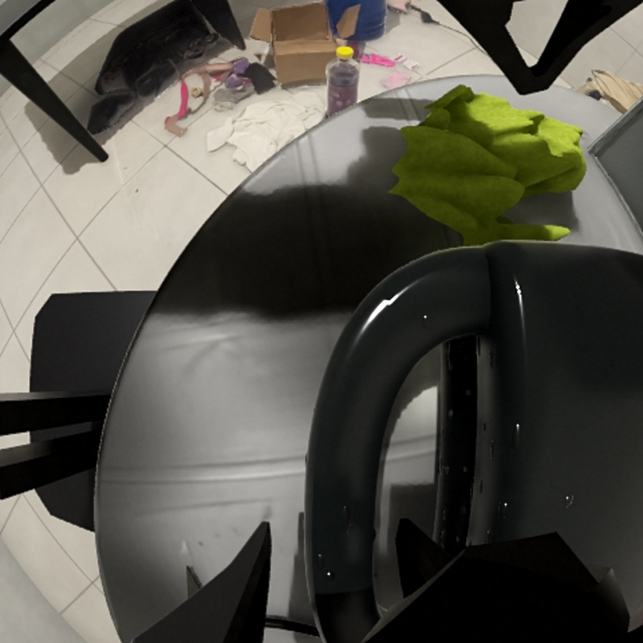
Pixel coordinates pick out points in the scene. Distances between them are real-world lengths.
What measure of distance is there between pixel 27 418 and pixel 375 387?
526 mm

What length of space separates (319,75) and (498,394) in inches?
50.42

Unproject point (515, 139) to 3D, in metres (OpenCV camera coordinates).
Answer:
(0.116, -0.111, 0.157)

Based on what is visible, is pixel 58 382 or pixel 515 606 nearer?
pixel 515 606

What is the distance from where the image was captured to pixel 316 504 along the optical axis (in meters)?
0.099

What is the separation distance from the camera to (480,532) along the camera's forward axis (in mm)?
91

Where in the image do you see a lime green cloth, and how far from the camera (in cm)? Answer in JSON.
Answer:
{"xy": [464, 164], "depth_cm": 15.4}

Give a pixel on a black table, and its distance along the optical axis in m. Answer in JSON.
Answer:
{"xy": [36, 91], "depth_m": 0.555}

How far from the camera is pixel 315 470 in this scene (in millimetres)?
101

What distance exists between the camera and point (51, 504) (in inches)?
22.67

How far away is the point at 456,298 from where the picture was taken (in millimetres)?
103

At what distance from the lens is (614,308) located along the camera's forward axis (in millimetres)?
87

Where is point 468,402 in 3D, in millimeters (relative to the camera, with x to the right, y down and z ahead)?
(62, 33, 127)

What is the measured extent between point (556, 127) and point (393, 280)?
0.683ft

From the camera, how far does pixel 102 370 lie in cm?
63.3

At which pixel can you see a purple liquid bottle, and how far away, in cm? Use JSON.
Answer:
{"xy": [344, 81], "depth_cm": 79.7}

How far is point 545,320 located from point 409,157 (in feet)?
0.391

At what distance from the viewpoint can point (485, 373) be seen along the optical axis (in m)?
0.106

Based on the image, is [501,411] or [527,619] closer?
[527,619]

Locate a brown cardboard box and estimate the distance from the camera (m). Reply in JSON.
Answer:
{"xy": [299, 32], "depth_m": 1.035}

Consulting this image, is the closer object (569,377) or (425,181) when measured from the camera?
(569,377)
